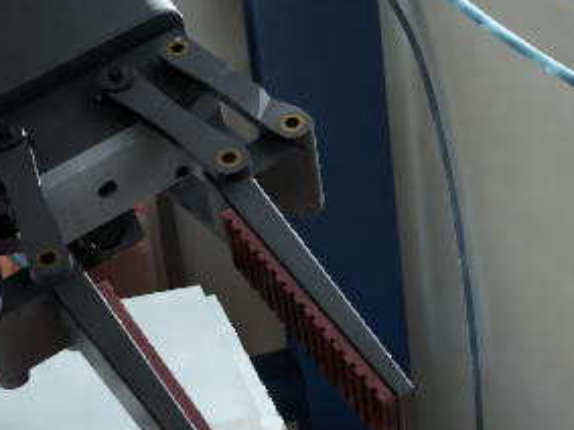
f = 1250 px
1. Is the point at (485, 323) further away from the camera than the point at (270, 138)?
Yes
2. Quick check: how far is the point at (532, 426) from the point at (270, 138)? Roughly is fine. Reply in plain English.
The point at (270, 138) lies at a distance from the point at (532, 426) of about 108 cm.
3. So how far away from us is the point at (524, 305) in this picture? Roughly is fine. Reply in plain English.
The distance between the lens and the point at (524, 305) is 130 cm.
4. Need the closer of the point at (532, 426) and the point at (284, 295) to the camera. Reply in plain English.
Between the point at (532, 426) and the point at (284, 295), the lens is nearest to the point at (284, 295).
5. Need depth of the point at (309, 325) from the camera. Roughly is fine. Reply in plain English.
The point at (309, 325) has a depth from the camera of 30 cm.
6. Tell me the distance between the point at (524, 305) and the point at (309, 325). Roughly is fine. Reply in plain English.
The actual distance between the point at (524, 305) and the point at (309, 325) is close to 103 cm.
